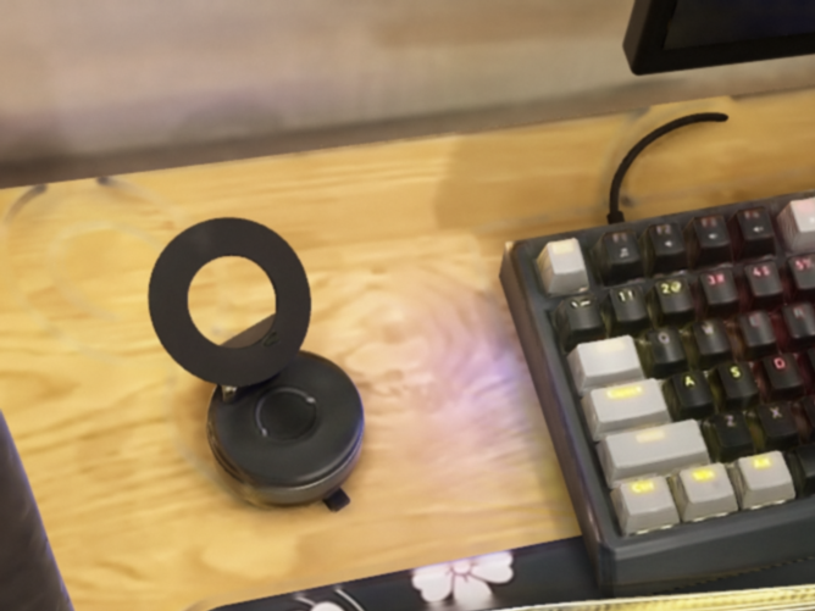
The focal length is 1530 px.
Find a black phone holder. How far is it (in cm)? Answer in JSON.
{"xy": [282, 423], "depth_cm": 58.0}
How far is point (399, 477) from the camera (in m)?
0.600
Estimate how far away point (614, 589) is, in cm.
57.8
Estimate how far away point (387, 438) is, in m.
0.608
